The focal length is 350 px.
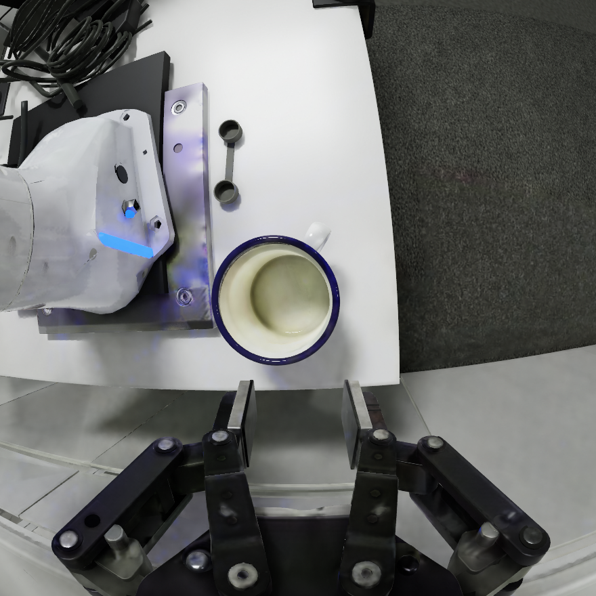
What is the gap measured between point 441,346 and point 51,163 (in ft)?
3.526

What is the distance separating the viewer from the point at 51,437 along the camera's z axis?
23.38 inches

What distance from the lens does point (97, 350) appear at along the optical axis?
0.358 metres

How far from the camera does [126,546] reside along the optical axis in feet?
0.225

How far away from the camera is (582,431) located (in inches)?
16.17

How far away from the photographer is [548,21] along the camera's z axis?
85.3cm

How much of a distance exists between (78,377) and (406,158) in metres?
1.039

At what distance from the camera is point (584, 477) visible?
303 millimetres

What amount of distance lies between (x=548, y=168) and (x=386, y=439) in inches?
50.39

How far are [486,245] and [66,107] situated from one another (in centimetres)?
111.5

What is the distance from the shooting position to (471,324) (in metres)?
1.010

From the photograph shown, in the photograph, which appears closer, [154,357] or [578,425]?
[154,357]

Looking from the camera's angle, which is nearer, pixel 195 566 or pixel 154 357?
pixel 195 566

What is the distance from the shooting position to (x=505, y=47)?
905 millimetres

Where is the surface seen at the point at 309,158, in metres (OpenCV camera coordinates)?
(0.011, -0.134, 0.314)

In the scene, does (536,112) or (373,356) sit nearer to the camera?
(373,356)

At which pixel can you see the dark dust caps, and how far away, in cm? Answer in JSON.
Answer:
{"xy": [230, 135], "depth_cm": 31.9}

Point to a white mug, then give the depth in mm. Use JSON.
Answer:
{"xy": [275, 312], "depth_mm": 325}

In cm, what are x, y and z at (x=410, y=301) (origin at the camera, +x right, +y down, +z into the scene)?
(34.8, 1.1, 103.2)
